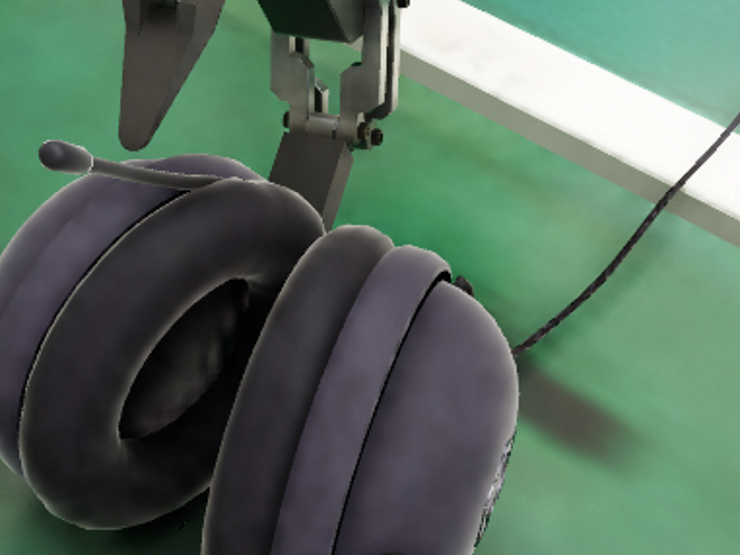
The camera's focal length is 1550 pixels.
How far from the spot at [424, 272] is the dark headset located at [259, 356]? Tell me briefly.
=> Approximately 0.047 m.
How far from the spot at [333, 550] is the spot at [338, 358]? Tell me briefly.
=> Approximately 0.044 m.
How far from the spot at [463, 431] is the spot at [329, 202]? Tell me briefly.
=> Approximately 0.137 m.
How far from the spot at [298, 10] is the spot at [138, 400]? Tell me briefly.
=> Approximately 0.124 m.
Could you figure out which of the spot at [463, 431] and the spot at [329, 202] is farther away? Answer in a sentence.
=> That's the spot at [329, 202].
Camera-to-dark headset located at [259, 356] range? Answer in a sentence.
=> The depth is 0.349 m.
